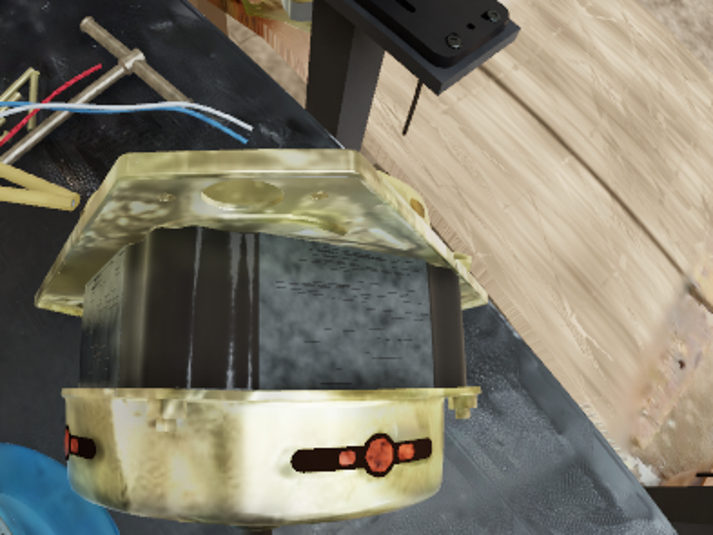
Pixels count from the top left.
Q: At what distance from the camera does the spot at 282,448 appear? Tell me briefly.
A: The spot at 282,448 appears at a camera distance of 11.2 centimeters.
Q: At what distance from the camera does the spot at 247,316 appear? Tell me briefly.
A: The spot at 247,316 appears at a camera distance of 11.9 centimeters.
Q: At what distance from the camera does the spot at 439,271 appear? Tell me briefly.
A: The spot at 439,271 appears at a camera distance of 16.4 centimeters.
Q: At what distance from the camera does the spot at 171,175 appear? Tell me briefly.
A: The spot at 171,175 appears at a camera distance of 8.7 centimeters.
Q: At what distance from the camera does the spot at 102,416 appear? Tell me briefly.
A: The spot at 102,416 appears at a camera distance of 11.8 centimeters.
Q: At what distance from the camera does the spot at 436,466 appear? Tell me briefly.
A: The spot at 436,466 appears at a camera distance of 14.1 centimeters.
